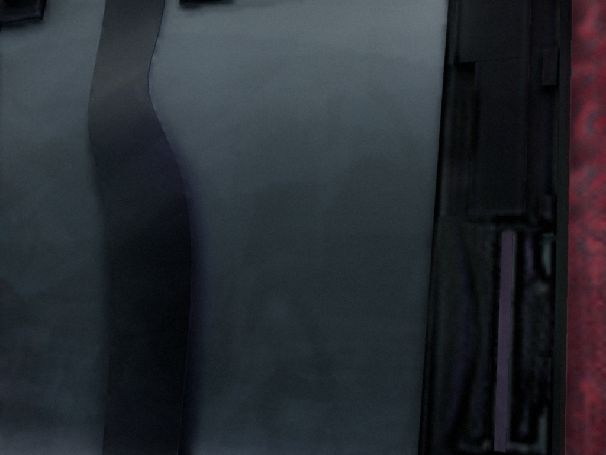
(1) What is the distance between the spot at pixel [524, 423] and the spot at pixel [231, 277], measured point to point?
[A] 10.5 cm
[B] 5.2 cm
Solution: [B] 5.2 cm
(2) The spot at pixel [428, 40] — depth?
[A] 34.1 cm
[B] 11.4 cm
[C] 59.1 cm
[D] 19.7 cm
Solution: [B] 11.4 cm
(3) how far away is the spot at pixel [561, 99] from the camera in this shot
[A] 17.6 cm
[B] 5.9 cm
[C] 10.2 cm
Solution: [C] 10.2 cm
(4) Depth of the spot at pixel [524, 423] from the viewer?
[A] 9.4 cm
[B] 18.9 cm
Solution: [A] 9.4 cm
